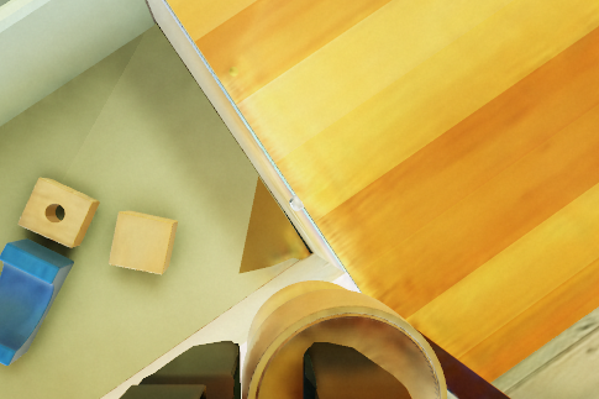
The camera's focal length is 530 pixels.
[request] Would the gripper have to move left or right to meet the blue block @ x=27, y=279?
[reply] Measured against the claw, the blue block @ x=27, y=279 lies left.
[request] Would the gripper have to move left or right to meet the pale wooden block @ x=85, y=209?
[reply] Measured against the claw, the pale wooden block @ x=85, y=209 lies left.
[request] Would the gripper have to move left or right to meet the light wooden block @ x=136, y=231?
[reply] Measured against the claw, the light wooden block @ x=136, y=231 lies left.
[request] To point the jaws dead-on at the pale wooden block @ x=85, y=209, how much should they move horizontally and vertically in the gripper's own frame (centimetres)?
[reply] The alignment correction needed for the pale wooden block @ x=85, y=209 in the gripper's own frame is 10.8 centimetres left and 4.4 centimetres up.
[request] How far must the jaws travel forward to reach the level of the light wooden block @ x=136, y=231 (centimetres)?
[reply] Along where the gripper points, the separation between its tips and the light wooden block @ x=136, y=231 is 15.2 centimetres.
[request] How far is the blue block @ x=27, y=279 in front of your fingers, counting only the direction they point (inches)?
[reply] Only counting the approach direction, the blue block @ x=27, y=279 is forward of the fingertip plane by 6.3 inches.
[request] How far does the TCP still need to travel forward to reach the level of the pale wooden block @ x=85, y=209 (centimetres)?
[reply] The gripper's remaining advance to be level with the pale wooden block @ x=85, y=209 is 16.1 centimetres.
